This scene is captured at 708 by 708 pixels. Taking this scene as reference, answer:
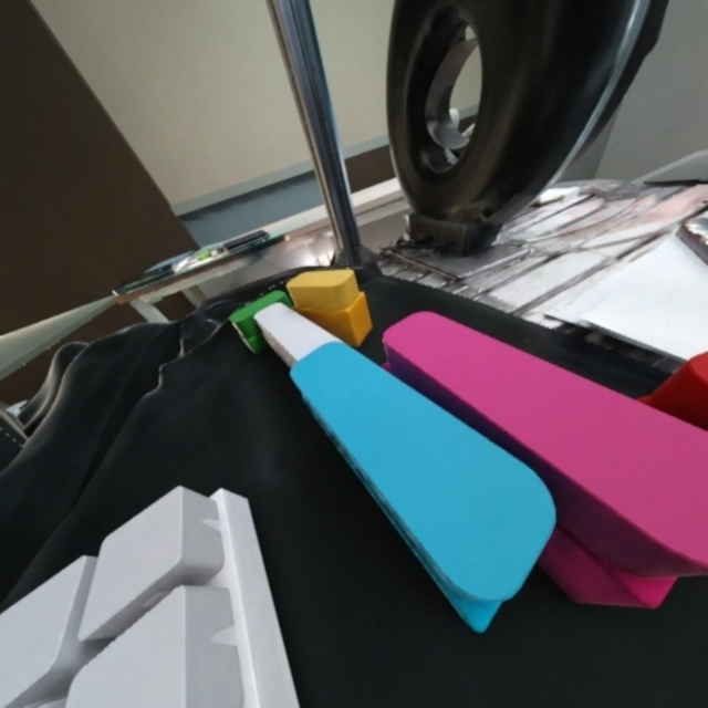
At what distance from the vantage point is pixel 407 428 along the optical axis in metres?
0.061

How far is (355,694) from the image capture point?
0.213ft

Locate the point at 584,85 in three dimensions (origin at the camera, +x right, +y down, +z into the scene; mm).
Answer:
(146, -169, 133)

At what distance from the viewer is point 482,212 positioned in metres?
0.214

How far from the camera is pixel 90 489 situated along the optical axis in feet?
0.445

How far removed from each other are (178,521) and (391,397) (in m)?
0.082

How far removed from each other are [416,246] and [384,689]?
0.316m

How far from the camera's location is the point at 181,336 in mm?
255

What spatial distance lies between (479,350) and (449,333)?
0.014 metres

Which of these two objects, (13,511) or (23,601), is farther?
(13,511)

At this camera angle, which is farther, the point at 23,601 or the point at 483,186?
the point at 483,186

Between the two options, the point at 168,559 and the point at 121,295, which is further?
the point at 121,295

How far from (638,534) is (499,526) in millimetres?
22

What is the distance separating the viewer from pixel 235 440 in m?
0.148

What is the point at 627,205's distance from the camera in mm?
247

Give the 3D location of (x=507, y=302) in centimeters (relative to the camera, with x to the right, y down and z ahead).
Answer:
(13.3, -4.5, 18.3)

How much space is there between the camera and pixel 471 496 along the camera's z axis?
4.6cm
